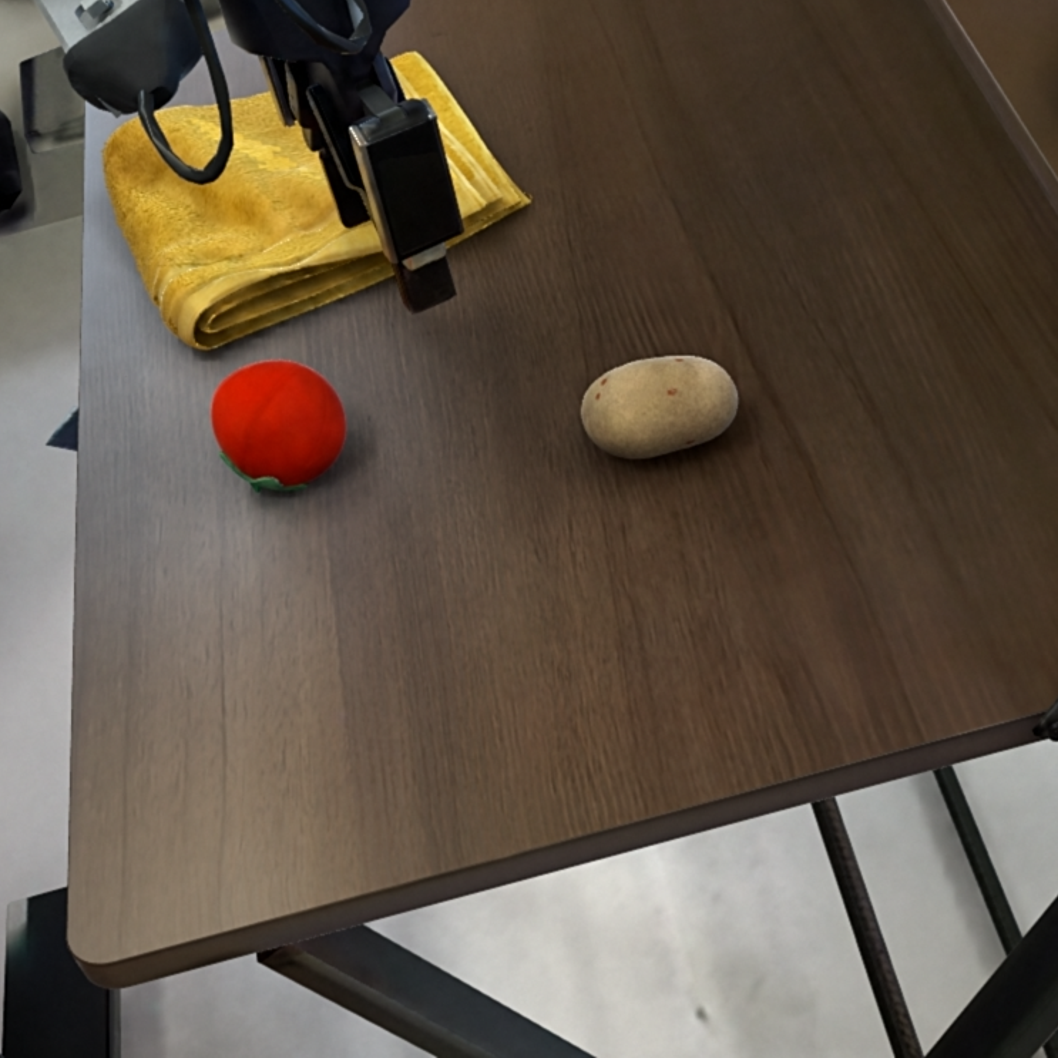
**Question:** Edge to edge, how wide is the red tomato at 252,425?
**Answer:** about 55 millimeters

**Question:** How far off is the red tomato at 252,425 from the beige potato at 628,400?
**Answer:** about 154 millimeters

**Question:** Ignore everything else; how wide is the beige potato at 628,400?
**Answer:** about 38 millimeters

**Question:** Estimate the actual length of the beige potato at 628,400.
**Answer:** about 63 millimeters

